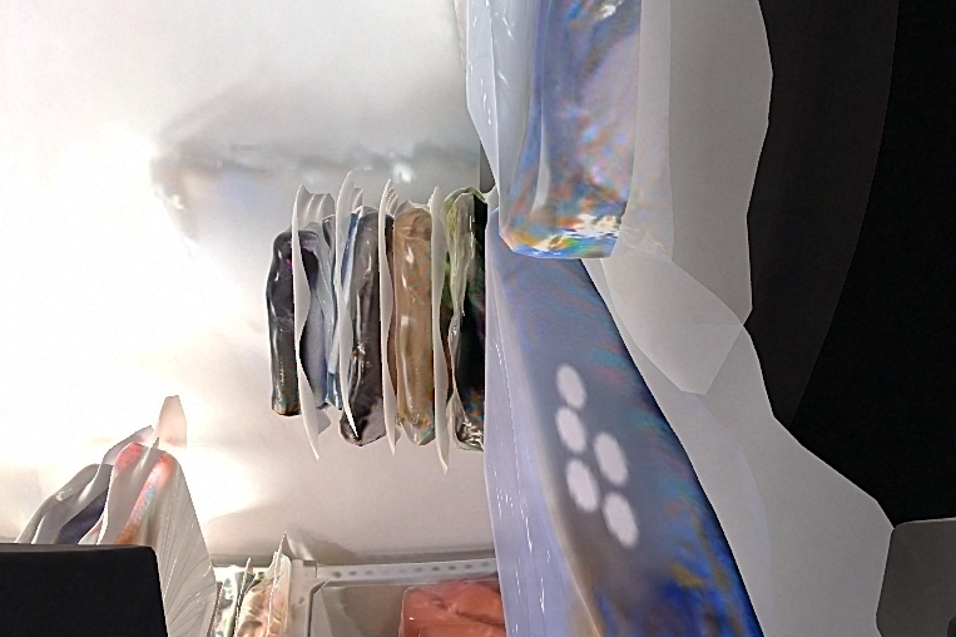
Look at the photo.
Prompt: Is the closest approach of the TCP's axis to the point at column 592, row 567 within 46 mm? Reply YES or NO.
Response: YES.

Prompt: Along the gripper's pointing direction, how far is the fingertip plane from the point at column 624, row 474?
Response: 69 mm.

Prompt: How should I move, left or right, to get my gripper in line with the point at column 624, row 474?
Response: Right for the point at column 624, row 474.

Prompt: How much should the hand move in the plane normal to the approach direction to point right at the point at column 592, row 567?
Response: The gripper should go 16 mm right and 19 mm down.

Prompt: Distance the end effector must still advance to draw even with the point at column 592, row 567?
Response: About 51 mm.

